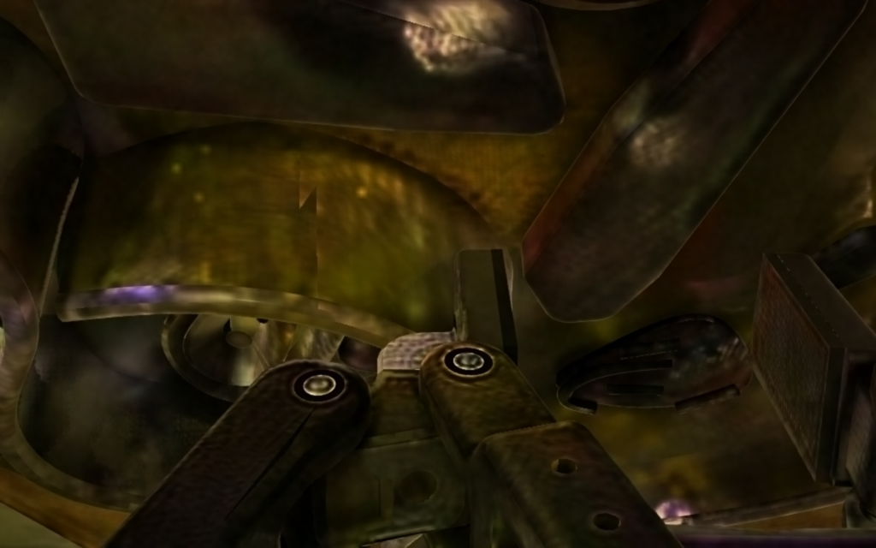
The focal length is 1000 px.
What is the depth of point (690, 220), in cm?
19.8
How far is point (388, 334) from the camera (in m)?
0.174
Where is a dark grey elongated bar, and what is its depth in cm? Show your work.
Location: (632, 231)
Edge pixels: (624, 93), (734, 178)
Span in pixels = √((734 − 624)² + (178 − 93)²) = 139 px
Actual span ≈ 2.7 cm
Distance from the camera = focal length × actual span ÷ span in pixels = 1000 × 2.7 ÷ 139 = 19.4 cm
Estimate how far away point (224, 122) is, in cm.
18.5
